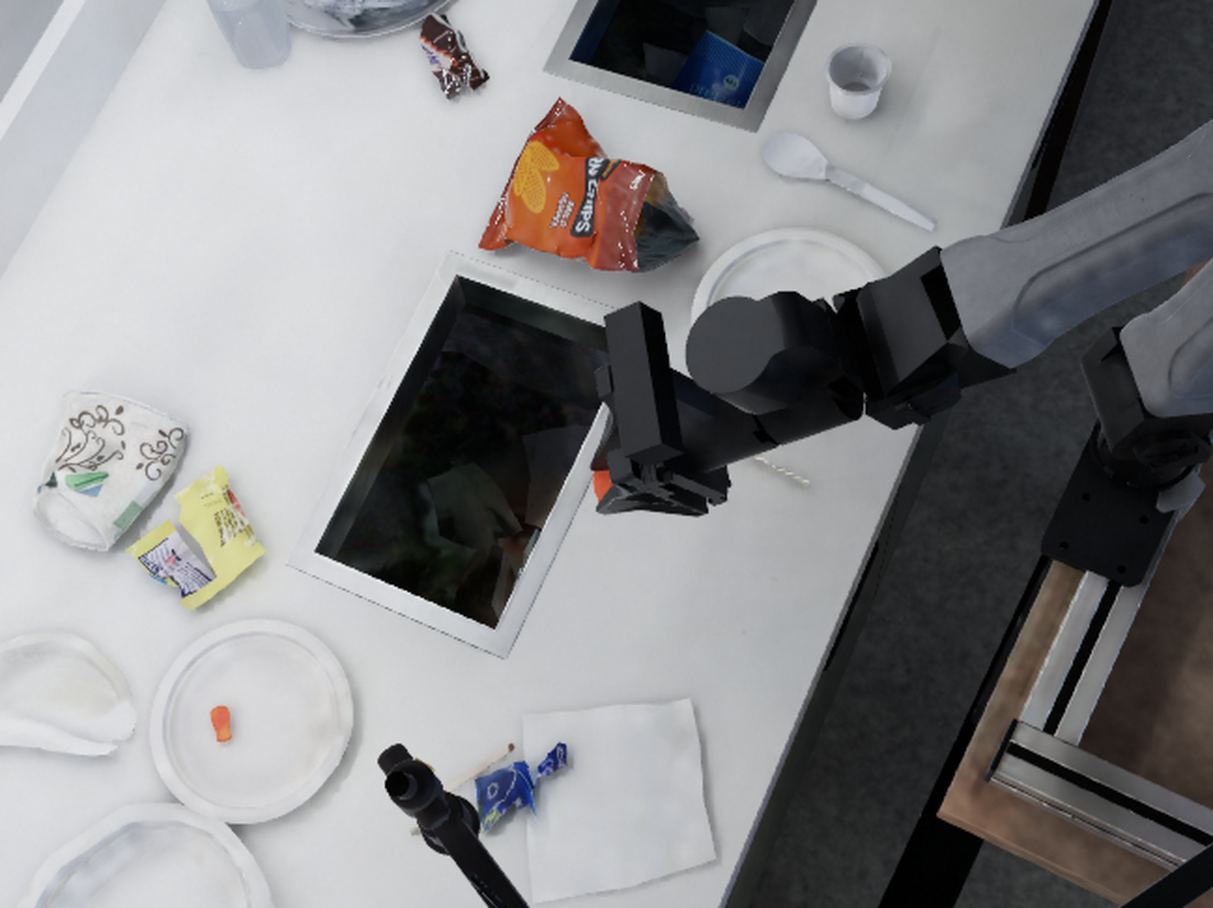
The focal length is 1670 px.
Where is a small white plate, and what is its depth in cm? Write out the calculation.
Position in the image: (275, 772)
Edges: (174, 795), (324, 645)
Size in pixels = √((324 − 174)² + (795 − 645)²) = 212 px
Physical size ≈ 15.2 cm
Distance = focal length × physical size / size in pixels = 1670 × 15.2 / 212 = 119.7 cm
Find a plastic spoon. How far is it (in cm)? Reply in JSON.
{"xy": [793, 161], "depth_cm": 131.0}
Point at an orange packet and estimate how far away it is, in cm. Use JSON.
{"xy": [576, 180], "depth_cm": 126.8}
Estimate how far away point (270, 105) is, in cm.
142.8
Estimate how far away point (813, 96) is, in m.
1.330
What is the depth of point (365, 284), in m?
1.345
